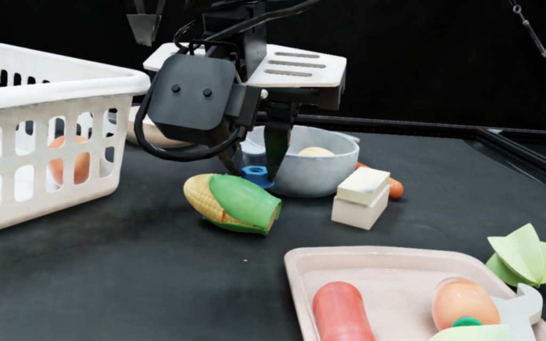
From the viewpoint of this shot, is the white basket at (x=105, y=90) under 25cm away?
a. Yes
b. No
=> b. No
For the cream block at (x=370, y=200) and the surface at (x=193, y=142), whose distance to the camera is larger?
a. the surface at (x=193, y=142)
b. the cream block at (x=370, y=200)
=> b. the cream block at (x=370, y=200)
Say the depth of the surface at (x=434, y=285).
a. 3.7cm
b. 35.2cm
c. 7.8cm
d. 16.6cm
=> b. 35.2cm
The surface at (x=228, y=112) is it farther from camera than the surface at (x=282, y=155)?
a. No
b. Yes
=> a. No
